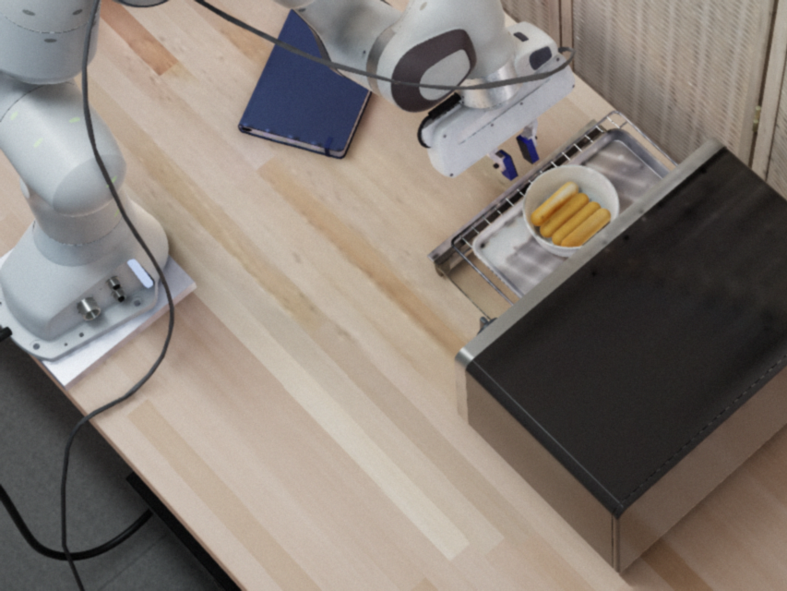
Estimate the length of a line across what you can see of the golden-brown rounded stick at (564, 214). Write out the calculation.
Physical span ≈ 7.3 cm
Opposite edges: (542, 235), (586, 195)
Apparent span = sqrt((586 - 542)^2 + (235 - 195)^2) = 59 px
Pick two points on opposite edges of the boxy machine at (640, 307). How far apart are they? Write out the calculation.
Physical span ≈ 43.6 cm
Opposite edges: (489, 445), (773, 188)
Apparent span = sqrt((773 - 489)^2 + (445 - 188)^2) = 383 px
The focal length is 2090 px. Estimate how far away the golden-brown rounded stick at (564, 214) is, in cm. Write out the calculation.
Depth = focal length * physical span / apparent span = 2090 * 7.3 / 59 = 258.6 cm
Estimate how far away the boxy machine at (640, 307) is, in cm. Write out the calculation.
Depth = focal length * physical span / apparent span = 2090 * 43.6 / 383 = 237.9 cm
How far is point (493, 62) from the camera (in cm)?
238.2
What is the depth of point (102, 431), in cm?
253.7
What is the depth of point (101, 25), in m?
2.804
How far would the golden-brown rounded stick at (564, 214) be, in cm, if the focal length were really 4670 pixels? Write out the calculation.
Depth = focal length * physical span / apparent span = 4670 * 7.3 / 59 = 577.8 cm
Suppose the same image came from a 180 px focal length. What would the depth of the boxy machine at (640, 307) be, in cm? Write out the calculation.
Depth = focal length * physical span / apparent span = 180 * 43.6 / 383 = 20.5 cm
